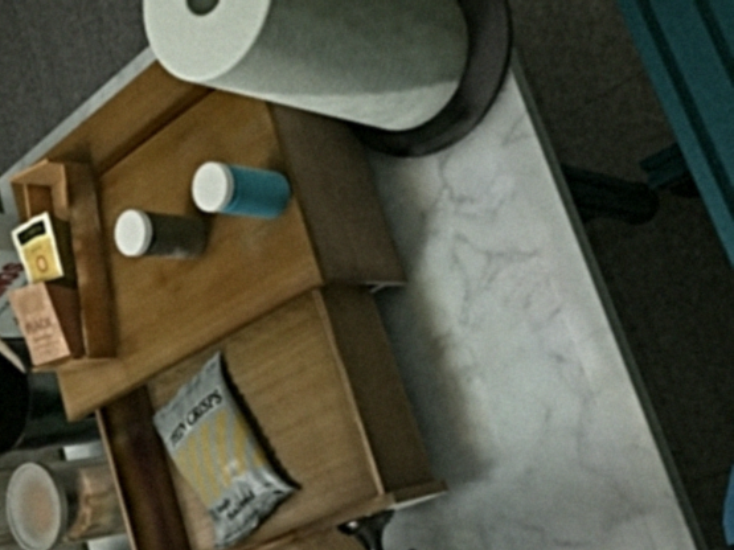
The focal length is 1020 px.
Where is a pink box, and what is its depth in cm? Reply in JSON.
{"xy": [39, 321], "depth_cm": 104.8}
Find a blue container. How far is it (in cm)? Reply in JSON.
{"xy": [273, 193], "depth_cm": 90.7}
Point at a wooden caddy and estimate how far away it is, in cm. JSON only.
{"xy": [68, 187], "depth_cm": 108.1}
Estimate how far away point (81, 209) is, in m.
1.088
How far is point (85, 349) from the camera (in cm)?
106.1
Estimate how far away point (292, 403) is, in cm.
105.6
